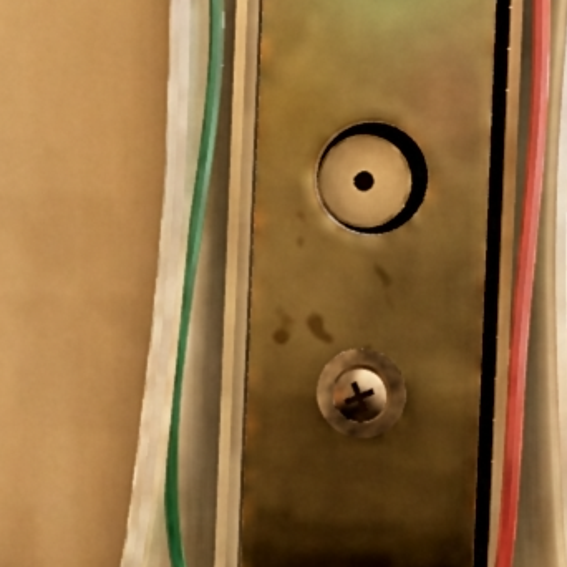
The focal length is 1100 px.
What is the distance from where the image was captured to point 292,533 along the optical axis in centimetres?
10.4

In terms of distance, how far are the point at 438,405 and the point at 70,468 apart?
0.062 m

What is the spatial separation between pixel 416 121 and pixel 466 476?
33 millimetres

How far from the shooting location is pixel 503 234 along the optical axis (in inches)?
3.91

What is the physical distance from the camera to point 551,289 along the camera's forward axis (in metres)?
0.097

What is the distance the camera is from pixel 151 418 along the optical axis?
102mm

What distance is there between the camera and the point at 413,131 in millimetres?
100

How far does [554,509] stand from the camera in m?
0.101

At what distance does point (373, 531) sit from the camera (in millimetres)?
103

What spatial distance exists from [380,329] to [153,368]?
2.1 centimetres

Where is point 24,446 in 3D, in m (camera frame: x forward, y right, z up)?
(0.147, -0.034, -0.021)

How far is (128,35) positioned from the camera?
0.146m

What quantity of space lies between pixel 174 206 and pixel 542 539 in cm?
4.6

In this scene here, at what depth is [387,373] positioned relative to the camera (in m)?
0.101

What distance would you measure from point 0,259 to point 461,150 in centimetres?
7.3

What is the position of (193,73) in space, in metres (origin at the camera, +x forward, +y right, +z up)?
(0.101, -0.008, 0.019)

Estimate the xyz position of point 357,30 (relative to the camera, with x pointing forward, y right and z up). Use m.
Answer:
(0.100, 0.007, 0.023)
